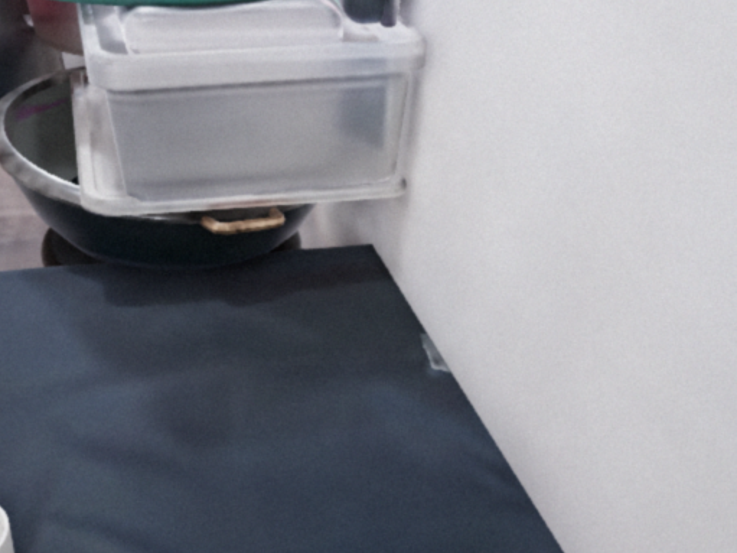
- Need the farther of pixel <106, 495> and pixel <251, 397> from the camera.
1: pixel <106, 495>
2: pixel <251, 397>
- 2
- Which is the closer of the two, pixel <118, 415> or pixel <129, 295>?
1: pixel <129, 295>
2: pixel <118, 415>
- 2
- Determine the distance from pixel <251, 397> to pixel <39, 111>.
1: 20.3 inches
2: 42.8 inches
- 1
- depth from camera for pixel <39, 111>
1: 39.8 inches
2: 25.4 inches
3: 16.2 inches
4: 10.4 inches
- 1
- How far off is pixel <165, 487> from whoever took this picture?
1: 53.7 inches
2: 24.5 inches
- 2
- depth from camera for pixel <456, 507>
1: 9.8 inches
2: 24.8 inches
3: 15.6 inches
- 2
